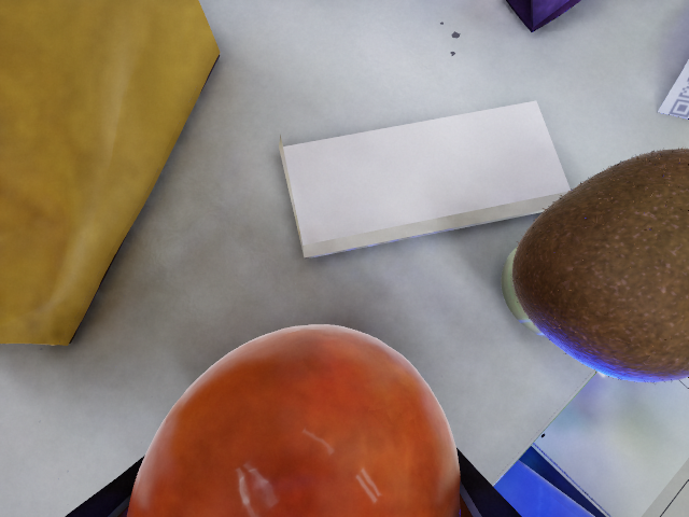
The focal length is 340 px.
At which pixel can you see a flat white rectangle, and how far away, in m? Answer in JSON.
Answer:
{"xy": [484, 148], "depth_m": 0.153}

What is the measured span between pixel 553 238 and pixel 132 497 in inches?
4.57

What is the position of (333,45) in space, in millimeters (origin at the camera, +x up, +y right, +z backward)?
(107, -6, -169)

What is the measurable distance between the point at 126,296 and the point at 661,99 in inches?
10.45

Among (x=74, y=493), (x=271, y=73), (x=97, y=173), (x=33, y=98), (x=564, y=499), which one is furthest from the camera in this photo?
(x=564, y=499)

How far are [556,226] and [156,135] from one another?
0.152 m

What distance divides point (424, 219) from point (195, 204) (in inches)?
4.05

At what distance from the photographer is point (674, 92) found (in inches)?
6.23

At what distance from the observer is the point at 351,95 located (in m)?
0.163

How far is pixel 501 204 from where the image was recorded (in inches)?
5.79

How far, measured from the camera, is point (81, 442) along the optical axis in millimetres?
131

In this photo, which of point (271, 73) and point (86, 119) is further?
point (271, 73)

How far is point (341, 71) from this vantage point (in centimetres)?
16.6

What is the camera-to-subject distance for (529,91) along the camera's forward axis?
0.164 metres

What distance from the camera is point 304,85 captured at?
16.5cm

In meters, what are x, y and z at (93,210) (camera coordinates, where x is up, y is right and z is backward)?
(0.016, -0.081, -0.109)

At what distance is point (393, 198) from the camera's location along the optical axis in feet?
0.485

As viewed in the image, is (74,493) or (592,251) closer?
(592,251)
